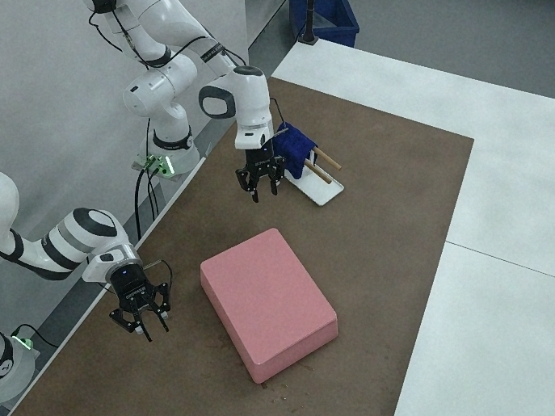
closest to lens, the white towel rack @ column 324, row 185 or the pink box @ column 283, row 297: the pink box
d(the pink box @ column 283, row 297, the white towel rack @ column 324, row 185): 1.5 ft
the pink box @ column 283, row 297 real width: 0.8 ft
